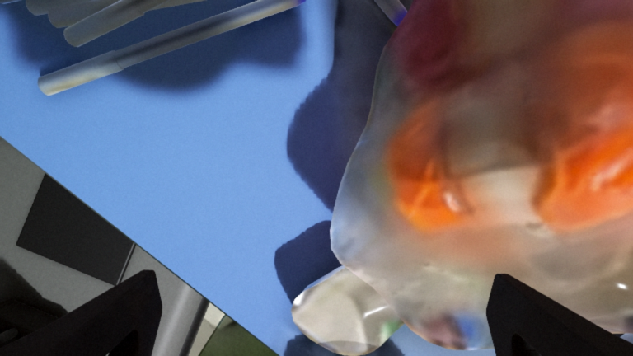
**Question:** What's the distance from my viewpoint to the spot at pixel x=500, y=186?
A. 0.146 metres
B. 0.103 metres
C. 0.072 metres
**Answer:** A.

**Question:** Can you tell how far the spot at pixel x=112, y=295 is from the camera?
A. 0.050 metres
B. 0.093 metres
**Answer:** B.

**Question:** how far away is the spot at pixel x=363, y=177 from the camera in this shot
A. 0.032 metres
B. 0.057 metres
C. 0.102 metres
D. 0.182 metres
**Answer:** D.

**Question:** How far does the camera sit from the spot at pixel x=388, y=229?
A. 0.098 metres
B. 0.316 metres
C. 0.176 metres
**Answer:** C.

